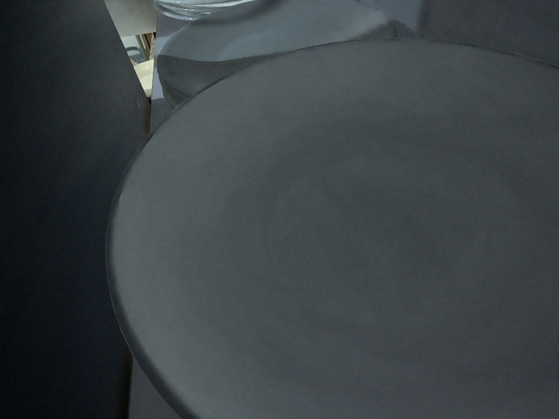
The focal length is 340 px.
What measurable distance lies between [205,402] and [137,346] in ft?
0.082

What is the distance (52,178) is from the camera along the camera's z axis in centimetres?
15.4

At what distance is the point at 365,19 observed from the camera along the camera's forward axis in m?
0.338

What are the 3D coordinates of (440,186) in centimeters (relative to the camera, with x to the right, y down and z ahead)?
(8.6, -1.2, 18.3)

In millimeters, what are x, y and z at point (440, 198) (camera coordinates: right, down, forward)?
(84, -6, 177)

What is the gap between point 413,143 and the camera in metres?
0.203

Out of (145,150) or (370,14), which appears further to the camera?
(370,14)

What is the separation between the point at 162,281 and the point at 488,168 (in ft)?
0.561

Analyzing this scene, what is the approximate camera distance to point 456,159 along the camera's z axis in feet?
0.625

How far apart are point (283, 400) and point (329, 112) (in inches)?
6.59

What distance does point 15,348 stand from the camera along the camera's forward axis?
0.111 metres

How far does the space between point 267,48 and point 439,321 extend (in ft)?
0.990

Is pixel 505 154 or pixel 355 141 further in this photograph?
pixel 355 141

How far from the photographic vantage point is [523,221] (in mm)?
158

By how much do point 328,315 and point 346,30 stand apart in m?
0.302

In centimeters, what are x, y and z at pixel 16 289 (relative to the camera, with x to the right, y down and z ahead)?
(-9.1, 2.8, 11.7)

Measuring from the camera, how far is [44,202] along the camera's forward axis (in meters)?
0.144

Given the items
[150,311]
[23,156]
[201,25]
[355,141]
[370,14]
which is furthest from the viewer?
[201,25]

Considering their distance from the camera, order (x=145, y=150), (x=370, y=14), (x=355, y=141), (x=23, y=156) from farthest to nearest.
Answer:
(x=370, y=14)
(x=355, y=141)
(x=145, y=150)
(x=23, y=156)

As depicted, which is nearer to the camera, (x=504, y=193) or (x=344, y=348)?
(x=344, y=348)

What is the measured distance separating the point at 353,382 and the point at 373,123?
15.3 centimetres

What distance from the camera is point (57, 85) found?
0.177m

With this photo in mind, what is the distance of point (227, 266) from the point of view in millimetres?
157
